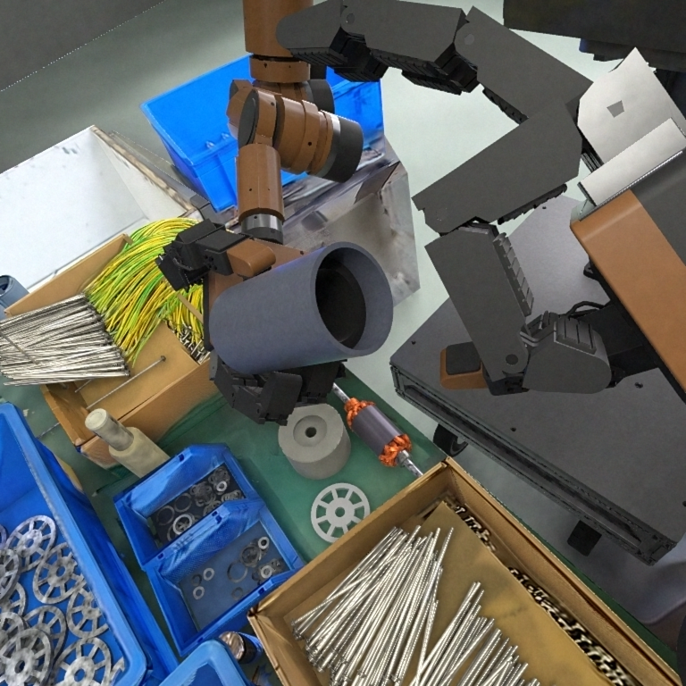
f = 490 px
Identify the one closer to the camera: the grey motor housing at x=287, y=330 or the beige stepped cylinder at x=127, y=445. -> The grey motor housing.
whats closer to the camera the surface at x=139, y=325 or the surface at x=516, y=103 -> The surface at x=516, y=103.
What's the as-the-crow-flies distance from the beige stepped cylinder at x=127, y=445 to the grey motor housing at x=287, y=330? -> Roughly 42.0 cm.
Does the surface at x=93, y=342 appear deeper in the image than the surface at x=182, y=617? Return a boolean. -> True
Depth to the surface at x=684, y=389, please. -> Roughly 13.4 cm.
